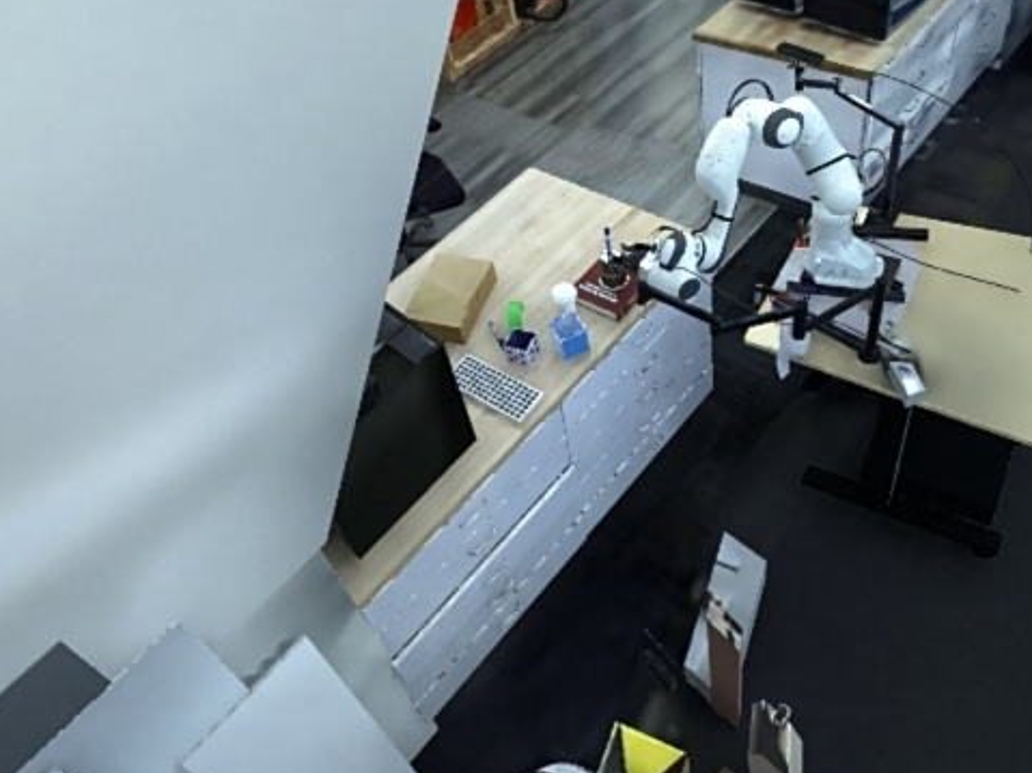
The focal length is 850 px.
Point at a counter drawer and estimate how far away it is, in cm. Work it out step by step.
Position in the image: (444, 582)
Endpoints: (384, 647), (566, 447)
Size in pixels = sqrt((566 - 384)^2 + (647 - 447)^2) = 270 px
Real size ≈ 78.0 cm
Depth = focal length * real size / size in pixels = 850 * 78.0 / 270 = 245.6 cm
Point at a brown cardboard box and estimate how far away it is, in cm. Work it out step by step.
Position in the image: (464, 289)
Endpoints: (422, 279), (482, 309)
Size in pixels = sqrt((482 - 422)^2 + (309 - 279)^2) = 67 px
Real size ≈ 22.9 cm
Depth = focal length * real size / size in pixels = 850 * 22.9 / 67 = 290.5 cm
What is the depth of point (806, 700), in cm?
258.3
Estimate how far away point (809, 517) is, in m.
2.993
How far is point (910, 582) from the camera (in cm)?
276.7
